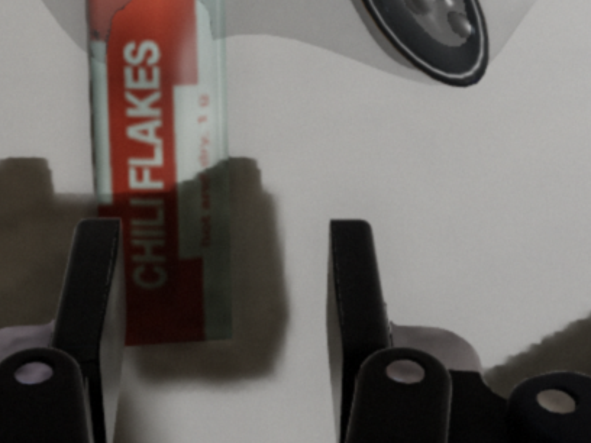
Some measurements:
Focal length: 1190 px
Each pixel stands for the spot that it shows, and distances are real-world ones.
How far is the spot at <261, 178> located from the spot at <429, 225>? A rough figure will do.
3 cm
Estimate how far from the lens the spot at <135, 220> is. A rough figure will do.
23 cm
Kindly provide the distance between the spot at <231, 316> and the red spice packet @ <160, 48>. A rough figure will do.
5 cm
